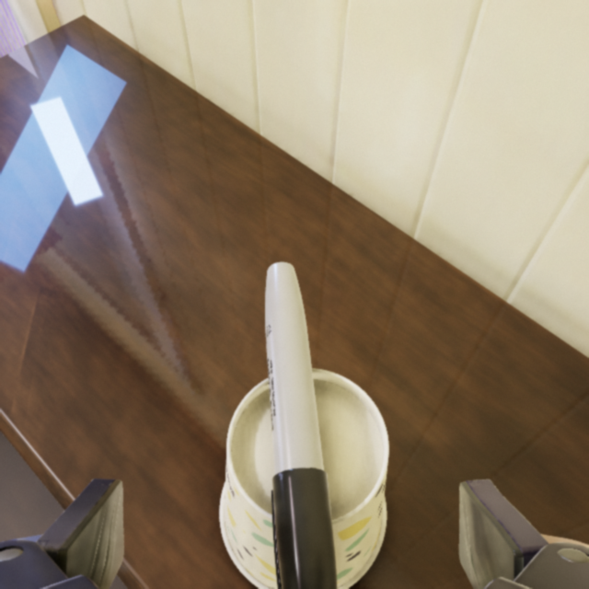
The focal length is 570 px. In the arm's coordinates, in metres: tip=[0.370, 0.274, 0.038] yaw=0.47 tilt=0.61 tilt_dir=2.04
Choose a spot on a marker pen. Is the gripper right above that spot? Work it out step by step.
Marker pen: pixel (293, 433)
Going straight down, the gripper lands at: (291, 513)
Offset right in the image ≈ 0.001 m
Offset up in the image ≈ 0.025 m
Image right, in the arm's axes = (cos(yaw), sin(yaw)) = (cos(0.47), sin(0.47)) = (0.892, 0.453)
Image up, in the arm's axes = (-sin(yaw), cos(yaw)) = (-0.453, 0.892)
Move = offset right * image right + offset up * image up = 0.001 * (0.892, 0.453) + 0.025 * (-0.453, 0.892) = (-0.010, 0.023) m
Goal = tip + move = (0.370, 0.274) + (-0.010, 0.023) = (0.360, 0.297) m
Distance to move = sqrt((-0.010)^2 + 0.023^2) = 0.025 m
Lined up (within 0.02 m)? 0.025 >= 0.02, so no
